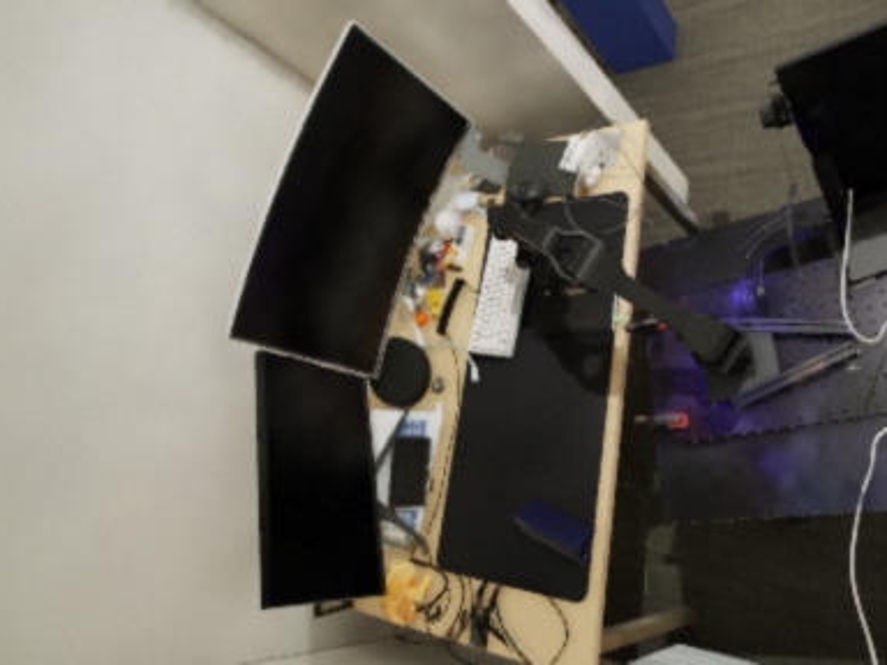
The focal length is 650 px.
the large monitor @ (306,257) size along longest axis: 0.72 m
